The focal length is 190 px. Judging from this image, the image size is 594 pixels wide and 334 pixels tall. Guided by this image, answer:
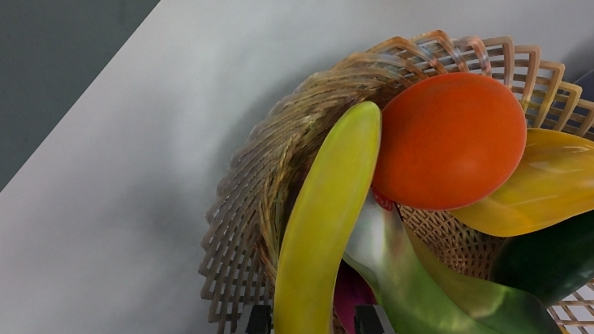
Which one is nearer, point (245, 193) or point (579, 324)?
point (245, 193)

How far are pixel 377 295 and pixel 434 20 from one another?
20.4cm

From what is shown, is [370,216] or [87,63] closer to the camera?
[370,216]

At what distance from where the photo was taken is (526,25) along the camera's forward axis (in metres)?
0.150

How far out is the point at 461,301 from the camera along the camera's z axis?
0.117 m

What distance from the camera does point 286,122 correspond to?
0.095 m

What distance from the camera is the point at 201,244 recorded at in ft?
0.282

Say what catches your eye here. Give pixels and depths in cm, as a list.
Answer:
- wicker basket [303, 110]: 10.1 cm
- orange fruit [467, 142]: 7.0 cm
- yellow banana [316, 262]: 9.0 cm

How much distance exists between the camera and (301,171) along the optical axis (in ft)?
0.399

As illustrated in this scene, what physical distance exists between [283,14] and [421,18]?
10.4cm

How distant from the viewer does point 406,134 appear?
0.085 metres

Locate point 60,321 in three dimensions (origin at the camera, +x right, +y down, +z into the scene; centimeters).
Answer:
(-18.8, 12.4, 15.5)

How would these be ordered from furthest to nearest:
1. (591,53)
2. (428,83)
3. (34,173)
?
(591,53) → (34,173) → (428,83)

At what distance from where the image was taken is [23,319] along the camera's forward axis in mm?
151

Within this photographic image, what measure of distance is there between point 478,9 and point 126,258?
33.8 cm

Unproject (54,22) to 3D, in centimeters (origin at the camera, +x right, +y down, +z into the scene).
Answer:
(-88.8, -53.3, 72.5)

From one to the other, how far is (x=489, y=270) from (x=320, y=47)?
0.790 feet

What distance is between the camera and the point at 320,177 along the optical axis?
0.303 feet
